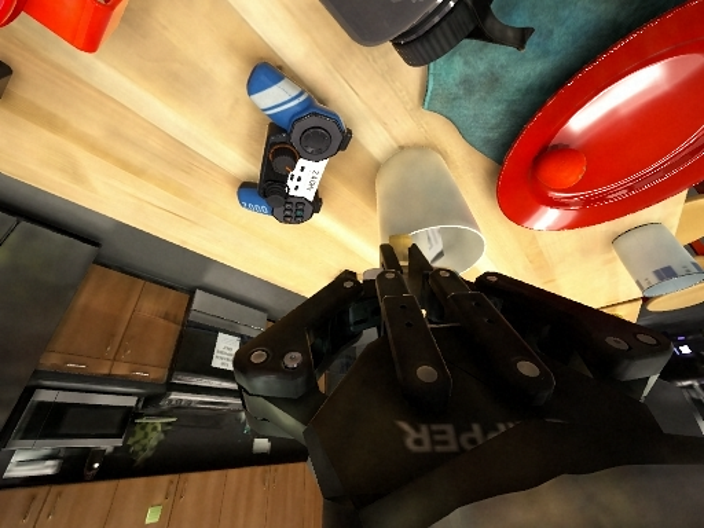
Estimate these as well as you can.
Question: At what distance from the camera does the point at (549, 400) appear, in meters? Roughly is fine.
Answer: 0.07 m

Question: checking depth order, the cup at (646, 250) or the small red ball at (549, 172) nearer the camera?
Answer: The small red ball

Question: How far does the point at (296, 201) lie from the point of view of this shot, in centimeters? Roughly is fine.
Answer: 30 cm

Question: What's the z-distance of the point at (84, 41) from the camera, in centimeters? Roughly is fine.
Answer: 15 cm

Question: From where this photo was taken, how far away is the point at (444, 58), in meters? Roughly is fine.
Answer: 0.23 m

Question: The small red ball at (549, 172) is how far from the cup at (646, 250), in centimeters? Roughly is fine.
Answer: 28 cm

